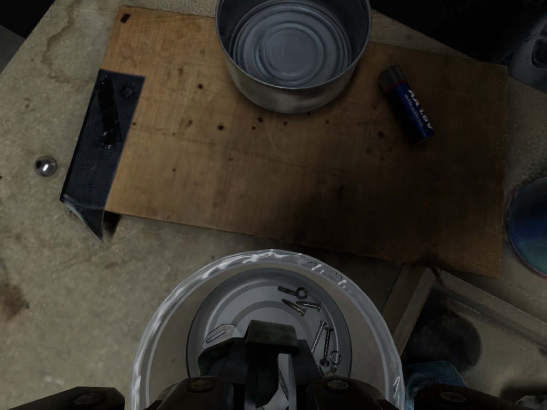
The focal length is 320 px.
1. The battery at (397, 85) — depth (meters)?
Approximately 0.194 m.
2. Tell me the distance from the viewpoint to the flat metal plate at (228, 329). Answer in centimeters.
The camera is 20.0 cm from the flat metal plate at (228, 329).
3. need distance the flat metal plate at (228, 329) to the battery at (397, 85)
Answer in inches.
Close to 7.1 in.
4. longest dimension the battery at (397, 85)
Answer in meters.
I make the battery at (397, 85) about 0.050 m.
